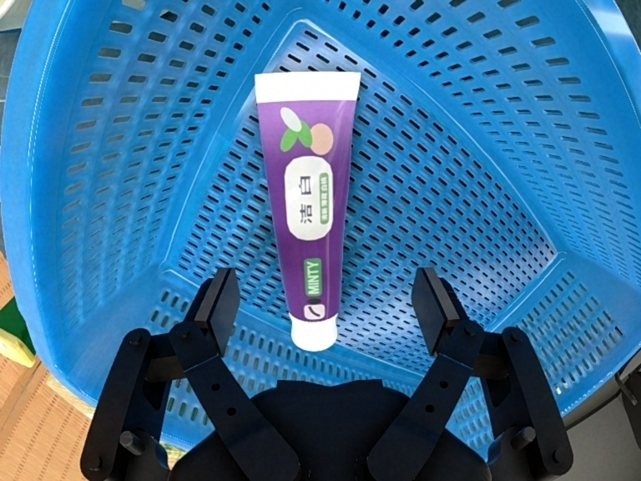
the purple toothpaste tube at (305, 202) L-R distance from jaws - 1.0cm left
gripper lateral delta to the spot at pixel (339, 77) - 0.6cm right
the spot at pixel (296, 98) left/right of gripper - left
finger alignment to the spot at pixel (294, 238) - 1.6cm left and 1.1cm up
end effector to the spot at pixel (339, 77) axial - 3.6cm
TCP vertical move in camera frame for the spot at pixel (296, 98) - up
